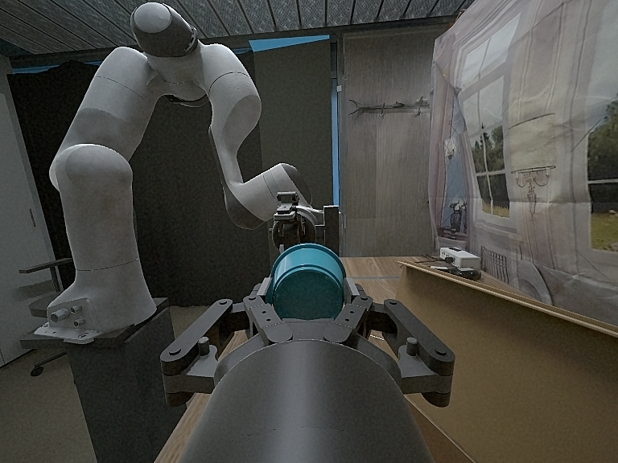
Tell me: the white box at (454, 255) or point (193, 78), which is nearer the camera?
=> point (193, 78)
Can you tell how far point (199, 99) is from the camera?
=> 59.9 cm
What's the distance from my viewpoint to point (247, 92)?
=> 49.2 cm
